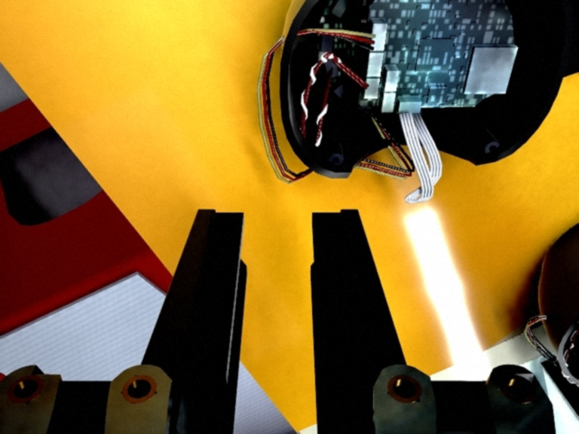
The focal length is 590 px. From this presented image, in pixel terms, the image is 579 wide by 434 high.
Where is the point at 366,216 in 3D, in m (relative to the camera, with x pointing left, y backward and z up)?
(-0.034, -0.264, 0.000)

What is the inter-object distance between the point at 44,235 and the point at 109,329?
13.7cm

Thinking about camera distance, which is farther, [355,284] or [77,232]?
[77,232]

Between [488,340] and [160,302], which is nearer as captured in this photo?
[488,340]

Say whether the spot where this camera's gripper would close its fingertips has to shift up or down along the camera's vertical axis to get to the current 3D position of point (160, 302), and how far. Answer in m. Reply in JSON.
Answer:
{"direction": "down", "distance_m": 0.083}

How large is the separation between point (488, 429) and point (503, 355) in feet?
0.89

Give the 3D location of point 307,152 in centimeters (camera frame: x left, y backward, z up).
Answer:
(-0.6, -18.3, 2.0)

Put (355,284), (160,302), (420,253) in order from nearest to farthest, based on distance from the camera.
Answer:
1. (355,284)
2. (420,253)
3. (160,302)

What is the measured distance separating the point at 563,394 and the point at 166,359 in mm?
296

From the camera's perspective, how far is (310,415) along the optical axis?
343mm

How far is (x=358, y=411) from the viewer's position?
0.377ft

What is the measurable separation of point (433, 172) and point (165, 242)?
0.12 metres

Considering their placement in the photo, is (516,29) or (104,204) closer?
(516,29)

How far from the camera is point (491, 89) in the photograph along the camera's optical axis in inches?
7.68

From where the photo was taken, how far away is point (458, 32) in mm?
184

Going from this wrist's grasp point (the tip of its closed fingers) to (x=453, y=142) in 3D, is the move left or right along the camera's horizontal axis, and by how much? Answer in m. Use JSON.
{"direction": "right", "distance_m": 0.060}

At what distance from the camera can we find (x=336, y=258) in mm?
140

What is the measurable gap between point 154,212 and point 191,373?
5.32 inches

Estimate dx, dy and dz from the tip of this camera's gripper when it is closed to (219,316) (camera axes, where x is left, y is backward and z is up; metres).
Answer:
(0.012, 0.036, -0.012)

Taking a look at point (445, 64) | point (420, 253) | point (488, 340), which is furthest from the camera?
point (488, 340)

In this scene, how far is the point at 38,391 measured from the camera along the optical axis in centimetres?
10.2

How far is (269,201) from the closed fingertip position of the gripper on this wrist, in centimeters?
8.9

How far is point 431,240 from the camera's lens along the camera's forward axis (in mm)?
282

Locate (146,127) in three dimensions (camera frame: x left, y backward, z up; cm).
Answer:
(5.3, -21.6, 3.3)

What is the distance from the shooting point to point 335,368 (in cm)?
11.3

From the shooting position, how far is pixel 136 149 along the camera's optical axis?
0.22m
